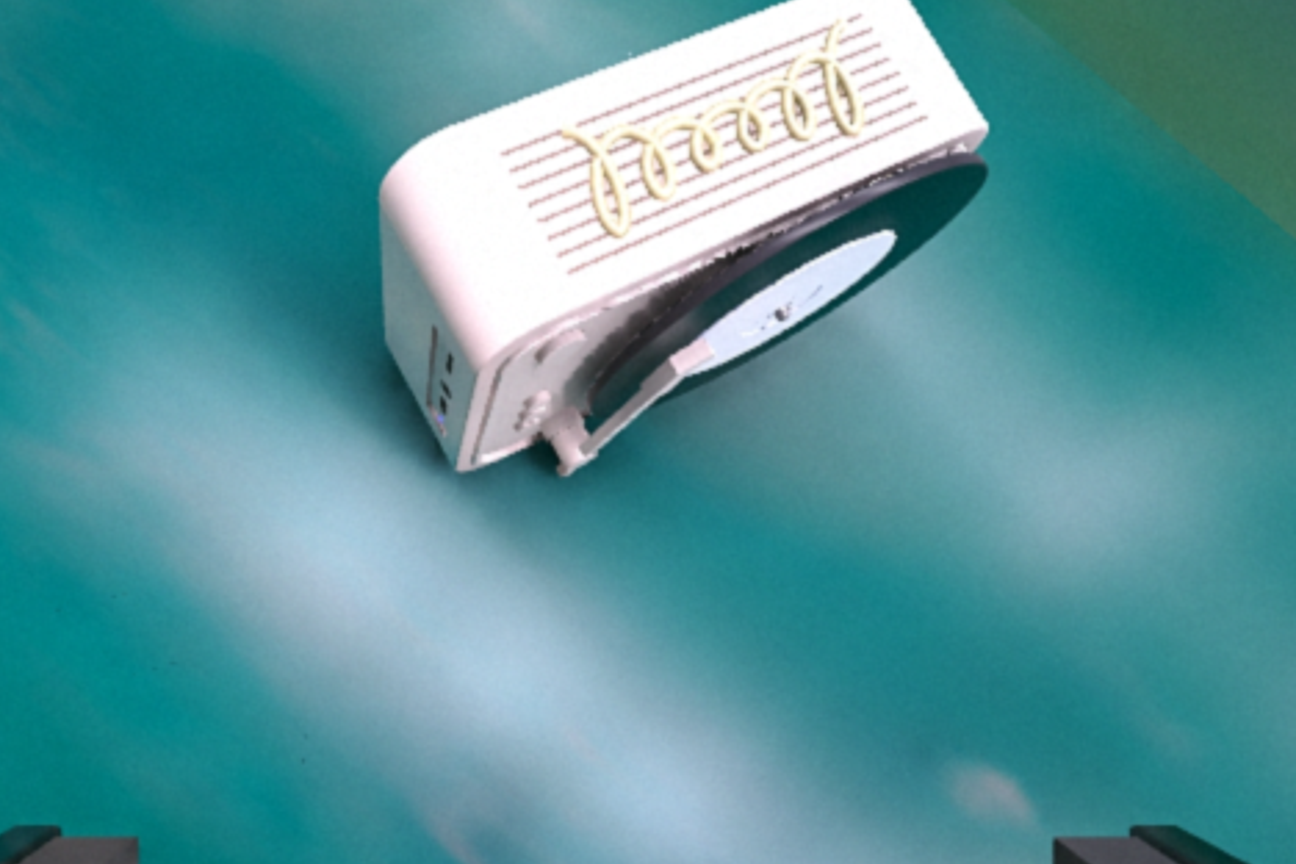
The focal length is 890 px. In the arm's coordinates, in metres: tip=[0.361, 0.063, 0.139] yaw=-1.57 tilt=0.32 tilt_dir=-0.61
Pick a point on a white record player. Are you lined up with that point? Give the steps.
White record player: pixel (682, 253)
Where the gripper would land: (481, 766)
Gap right in the picture ≈ 0.027 m
Gap up in the picture ≈ 0.097 m
Picture right, in the arm's axes = (cos(yaw), sin(yaw)) = (cos(-1.57), sin(-1.57)) = (0.001, -1.000)
Picture up, in the arm's axes = (-sin(yaw), cos(yaw)) = (1.000, 0.001)
Move = gap right * picture right + gap up * picture up = 0.027 * (0.001, -1.000) + 0.097 * (1.000, 0.001) = (0.097, -0.027) m
New position = tip + move = (0.361, 0.063) + (0.097, -0.027) = (0.458, 0.036) m
Distance to move = sqrt(0.097^2 + (-0.027)^2) = 0.101 m
Lined up (within 0.02 m)? 0.101 >= 0.02, so no
